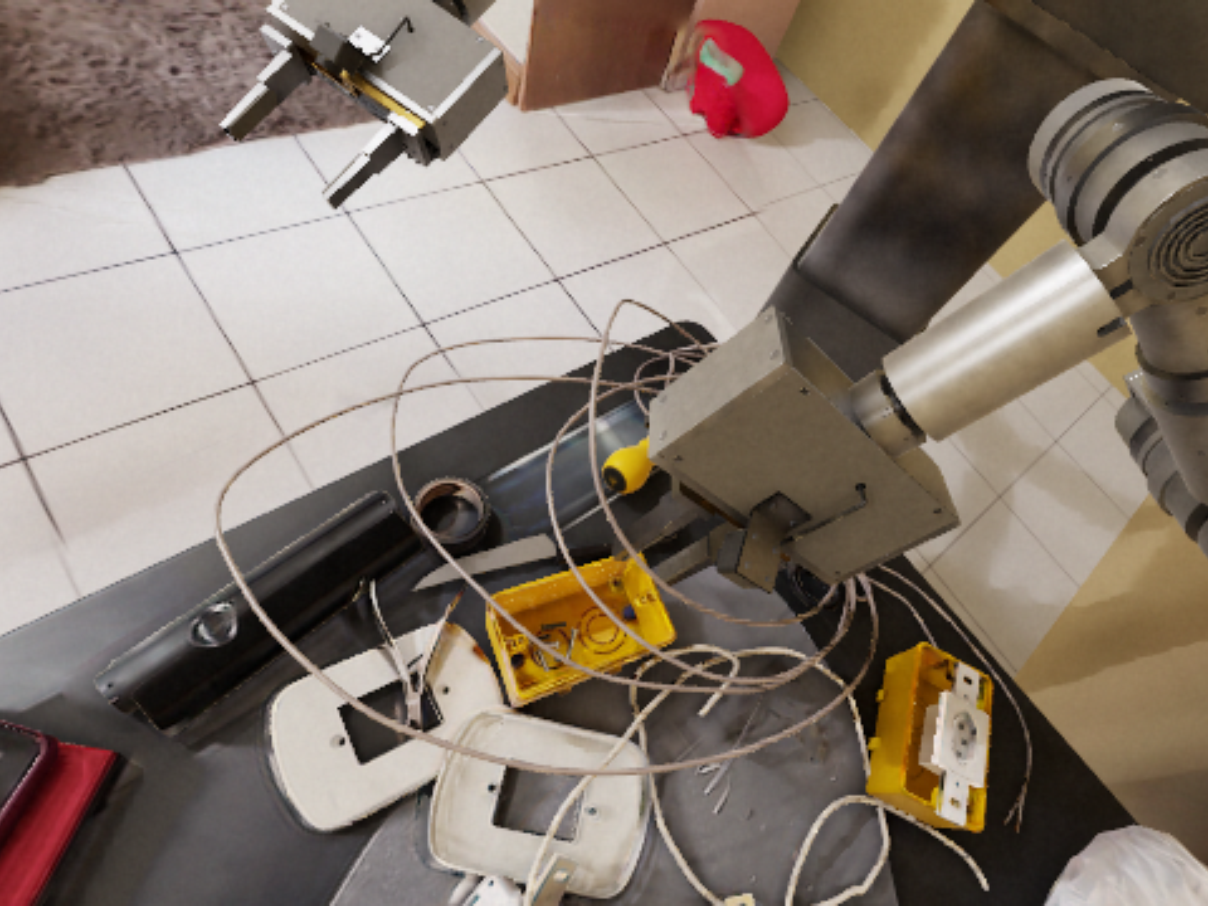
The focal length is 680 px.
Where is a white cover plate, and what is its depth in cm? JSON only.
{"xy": [308, 778], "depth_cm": 36.6}
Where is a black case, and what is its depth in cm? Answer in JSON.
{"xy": [195, 645], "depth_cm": 36.5}
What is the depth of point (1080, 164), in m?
0.284
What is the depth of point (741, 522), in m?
0.355
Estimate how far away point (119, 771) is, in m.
0.347
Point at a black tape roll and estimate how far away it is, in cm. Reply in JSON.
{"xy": [464, 539], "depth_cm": 44.6}
